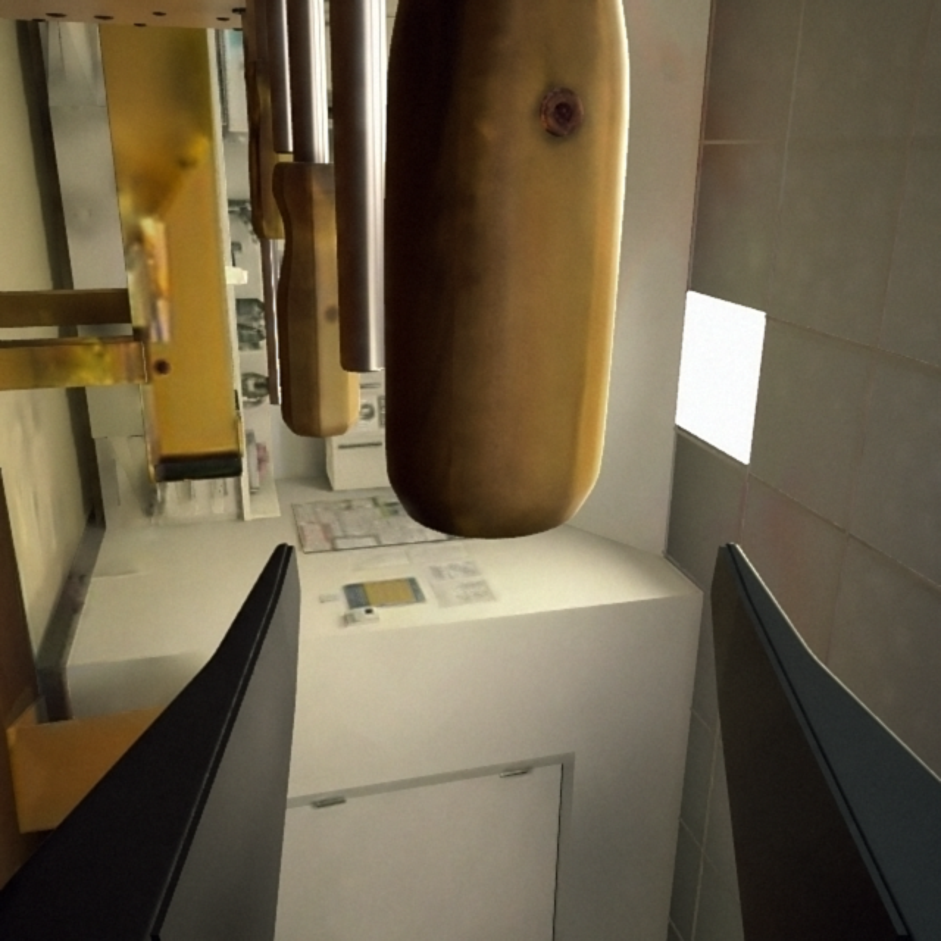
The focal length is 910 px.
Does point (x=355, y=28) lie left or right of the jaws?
left
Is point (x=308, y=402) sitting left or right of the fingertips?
left
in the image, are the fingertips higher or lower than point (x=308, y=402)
lower
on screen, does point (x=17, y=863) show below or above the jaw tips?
below
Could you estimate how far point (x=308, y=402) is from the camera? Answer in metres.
0.425
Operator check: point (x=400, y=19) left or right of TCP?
left
